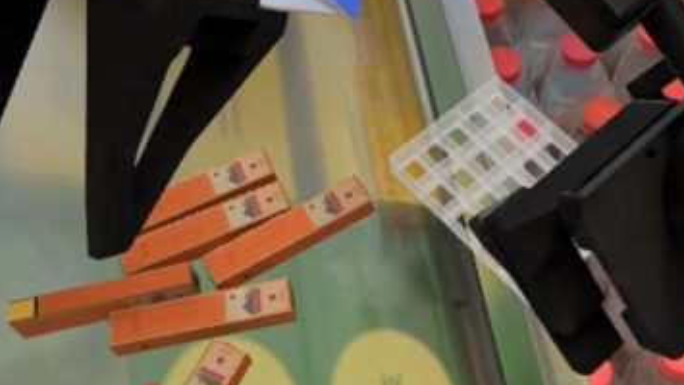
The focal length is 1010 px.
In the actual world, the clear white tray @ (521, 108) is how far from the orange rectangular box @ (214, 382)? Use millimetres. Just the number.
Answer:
194
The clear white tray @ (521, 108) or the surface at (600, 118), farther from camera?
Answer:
surface at (600, 118)
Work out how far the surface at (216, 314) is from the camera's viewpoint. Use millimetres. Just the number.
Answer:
460
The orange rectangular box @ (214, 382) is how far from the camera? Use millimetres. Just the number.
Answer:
444
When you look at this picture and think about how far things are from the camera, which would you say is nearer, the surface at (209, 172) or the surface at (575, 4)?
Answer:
surface at (575, 4)
